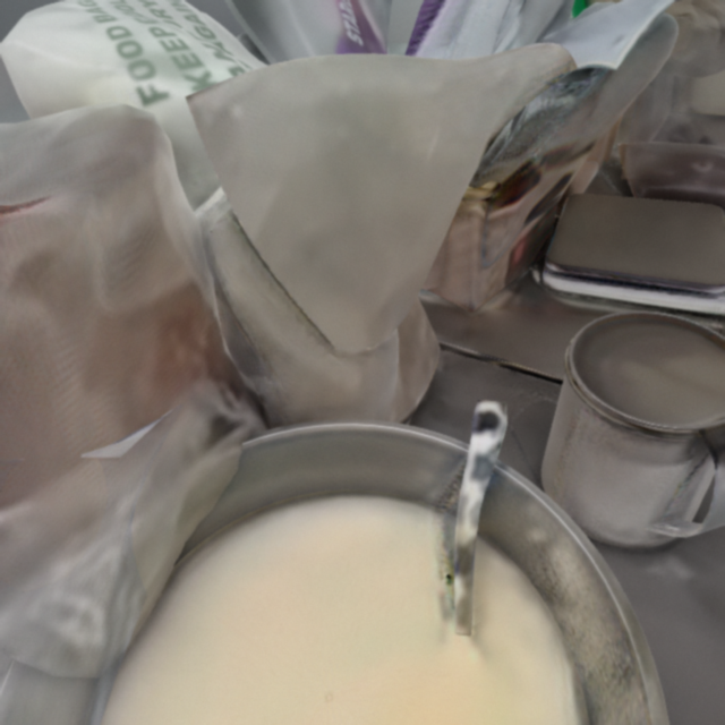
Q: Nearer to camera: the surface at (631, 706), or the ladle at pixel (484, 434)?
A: The surface at (631, 706)
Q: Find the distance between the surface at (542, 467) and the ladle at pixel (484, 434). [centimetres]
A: 10.1 cm
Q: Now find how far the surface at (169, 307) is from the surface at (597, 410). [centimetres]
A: 19.8 cm
